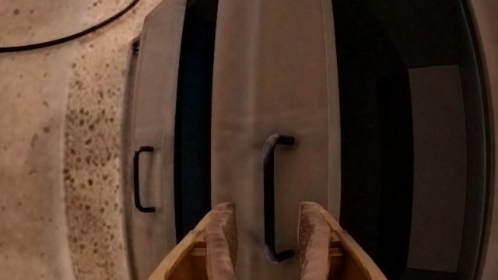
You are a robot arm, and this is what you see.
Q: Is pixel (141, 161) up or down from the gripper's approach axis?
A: down
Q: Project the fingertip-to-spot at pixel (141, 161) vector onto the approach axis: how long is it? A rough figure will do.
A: 23 cm
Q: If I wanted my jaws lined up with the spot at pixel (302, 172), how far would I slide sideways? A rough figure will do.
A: right by 3 cm
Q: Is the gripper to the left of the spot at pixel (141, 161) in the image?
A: nope
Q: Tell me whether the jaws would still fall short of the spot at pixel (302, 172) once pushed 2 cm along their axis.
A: yep
